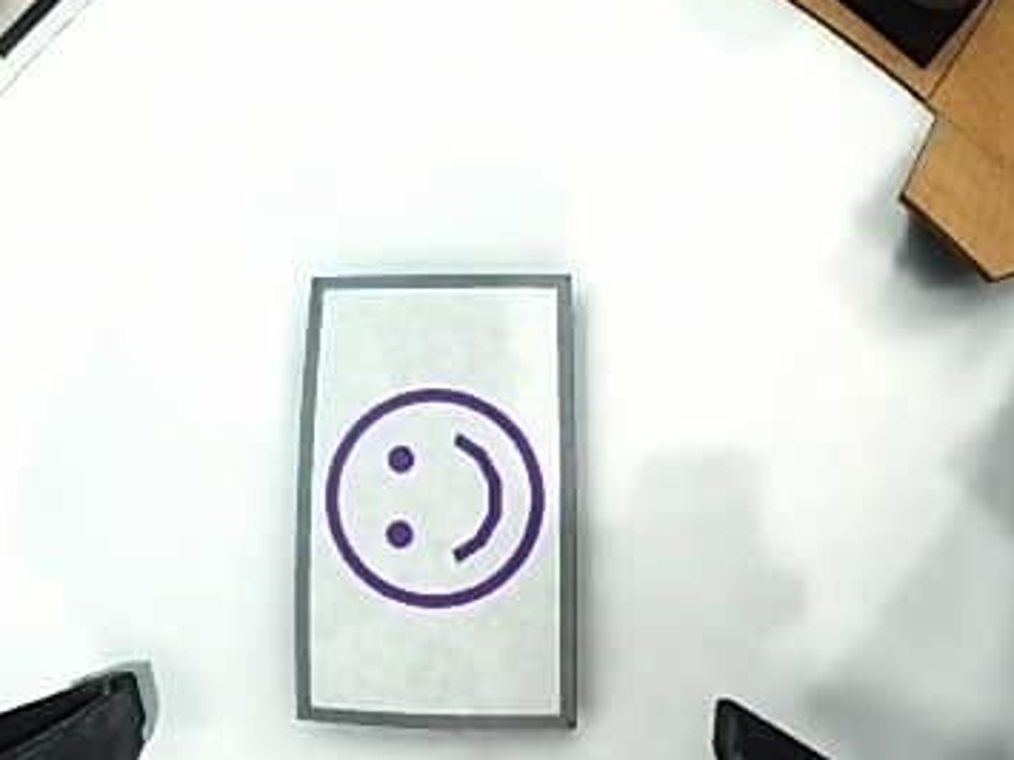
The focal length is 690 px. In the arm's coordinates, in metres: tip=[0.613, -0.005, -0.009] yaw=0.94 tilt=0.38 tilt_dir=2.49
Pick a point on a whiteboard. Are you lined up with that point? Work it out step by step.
Whiteboard: pixel (461, 412)
Where the gripper would land: (448, 667)
Error right in the image ≈ 0.002 m
Error up in the image ≈ 0.055 m
Image right, in the arm's axes = (cos(yaw), sin(yaw)) = (cos(0.94), sin(0.94)) = (0.590, 0.808)
Image up, in the arm's axes = (-sin(yaw), cos(yaw)) = (-0.808, 0.590)
Move = error right × image right + error up × image up = 0.002 × (0.590, 0.808) + 0.055 × (-0.808, 0.590) = (-0.043, 0.034) m
Goal = tip + move = (0.613, -0.005) + (-0.043, 0.034) = (0.570, 0.029) m
Length of the move = √((-0.043)² + 0.034²) = 0.055 m
Lined up (within 0.02 m)? 0.055 ≥ 0.02, so no
